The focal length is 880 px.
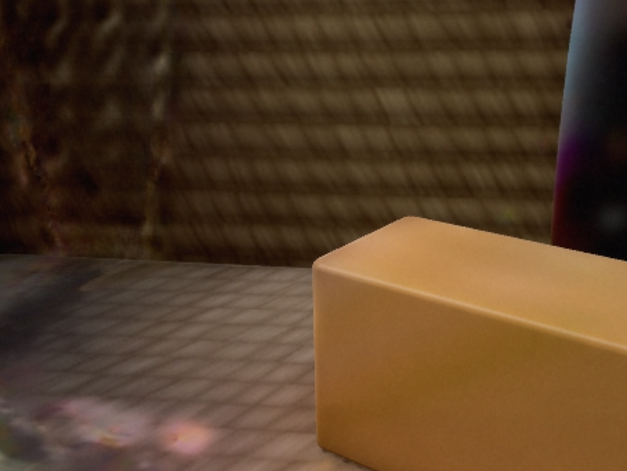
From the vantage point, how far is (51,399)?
0.649ft

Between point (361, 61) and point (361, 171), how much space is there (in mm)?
32

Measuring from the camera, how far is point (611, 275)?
0.506ft

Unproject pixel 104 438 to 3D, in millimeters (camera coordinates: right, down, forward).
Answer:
(-43, 42, 183)

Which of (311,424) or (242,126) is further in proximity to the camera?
(242,126)

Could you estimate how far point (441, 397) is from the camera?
0.153 m

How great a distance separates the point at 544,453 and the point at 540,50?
0.133 m

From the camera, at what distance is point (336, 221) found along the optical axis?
0.265 m

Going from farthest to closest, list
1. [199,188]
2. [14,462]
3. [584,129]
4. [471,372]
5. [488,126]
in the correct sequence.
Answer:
[199,188], [488,126], [584,129], [14,462], [471,372]

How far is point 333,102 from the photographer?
0.256 m

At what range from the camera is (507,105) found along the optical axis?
0.247 metres

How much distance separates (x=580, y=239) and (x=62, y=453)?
0.417 feet

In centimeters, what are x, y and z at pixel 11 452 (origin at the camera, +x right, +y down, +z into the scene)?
(-6.1, 4.4, 17.8)

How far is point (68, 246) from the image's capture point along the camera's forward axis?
0.284 metres

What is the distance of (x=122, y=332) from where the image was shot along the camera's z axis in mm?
230

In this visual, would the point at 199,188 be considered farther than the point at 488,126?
Yes

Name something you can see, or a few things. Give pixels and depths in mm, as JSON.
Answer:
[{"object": "orange block", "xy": [540, 448], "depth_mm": 143}]

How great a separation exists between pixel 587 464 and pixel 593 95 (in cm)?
9.4
